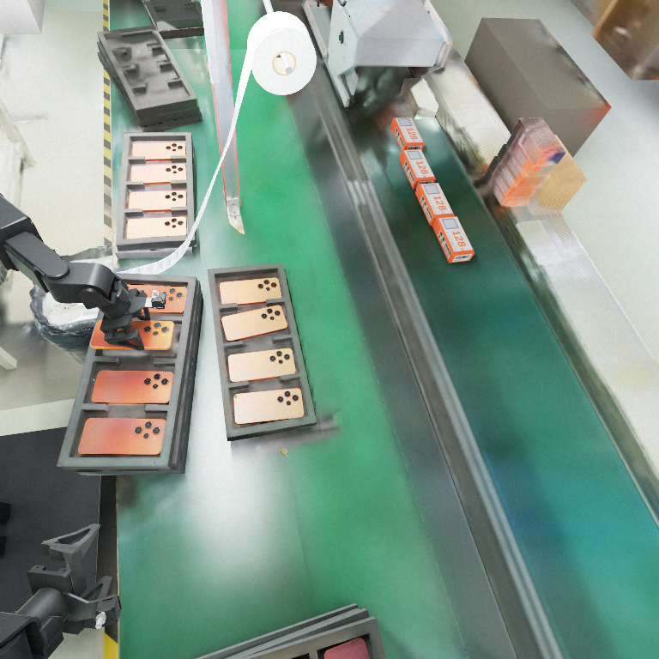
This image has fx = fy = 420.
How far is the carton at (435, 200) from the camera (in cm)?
148.6
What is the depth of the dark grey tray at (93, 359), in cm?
94.7
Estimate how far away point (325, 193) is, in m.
1.513
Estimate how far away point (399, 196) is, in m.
1.562
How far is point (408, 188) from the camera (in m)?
1.588
